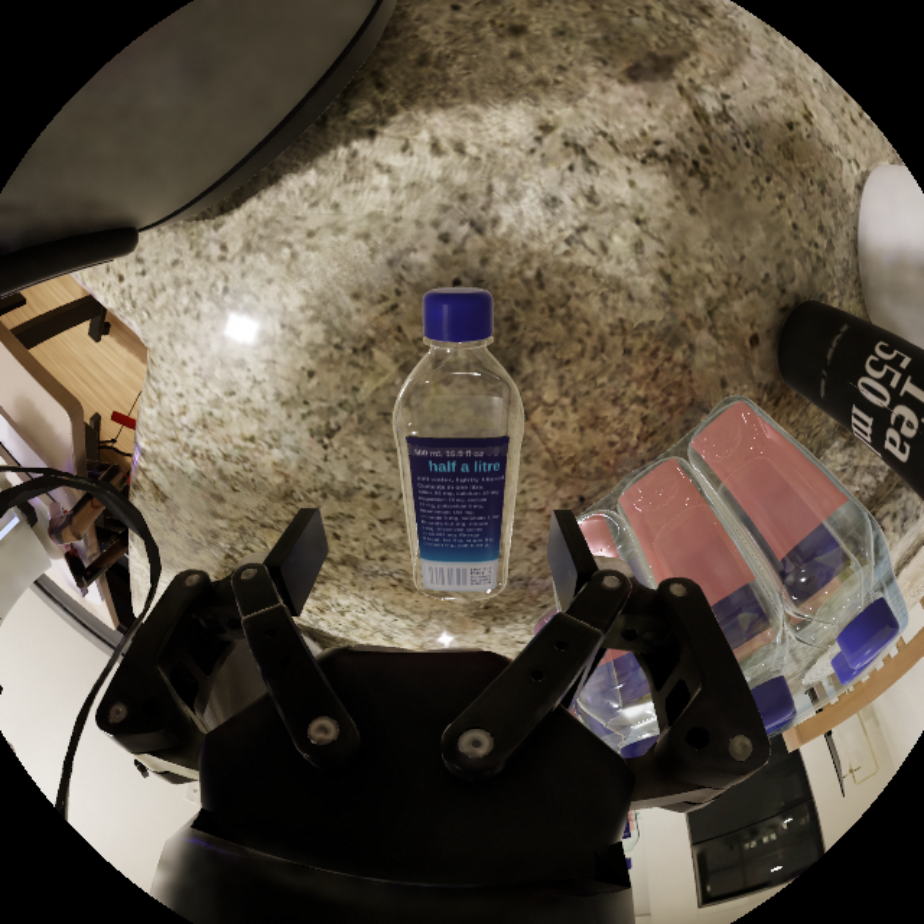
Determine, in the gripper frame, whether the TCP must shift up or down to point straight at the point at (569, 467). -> down
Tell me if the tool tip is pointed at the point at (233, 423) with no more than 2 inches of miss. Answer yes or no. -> no
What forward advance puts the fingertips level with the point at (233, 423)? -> 3.4 inches
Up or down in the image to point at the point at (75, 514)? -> down
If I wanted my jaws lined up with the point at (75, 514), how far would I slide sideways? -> 17.0 inches left
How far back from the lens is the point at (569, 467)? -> 9.2 inches
